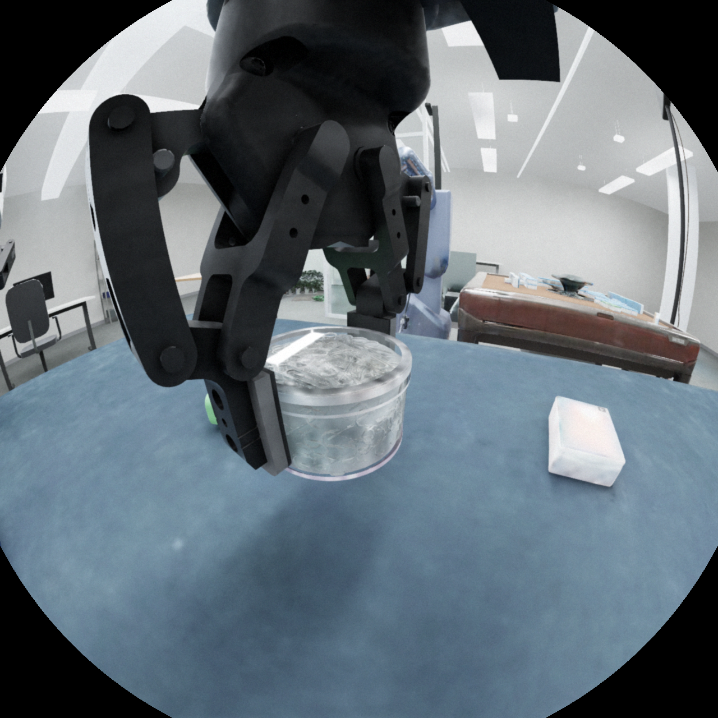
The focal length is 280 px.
Next: the spot at pixel x=220, y=197 or the white small box near x=574, y=433, which is closer to the camera? -> the spot at pixel x=220, y=197
Next: the spot at pixel x=400, y=190 or the spot at pixel x=381, y=189, which is closer to the camera? -> the spot at pixel x=381, y=189
Next: the spot at pixel x=397, y=180 or the spot at pixel x=492, y=441, which is closer to the camera? -> the spot at pixel x=397, y=180
Next: the spot at pixel x=330, y=633 or the spot at pixel x=251, y=567, which is closer to the camera? -> the spot at pixel x=330, y=633
How much is the distance from the spot at pixel x=330, y=633 to the white small box near x=574, y=433? -> approx. 179 millimeters
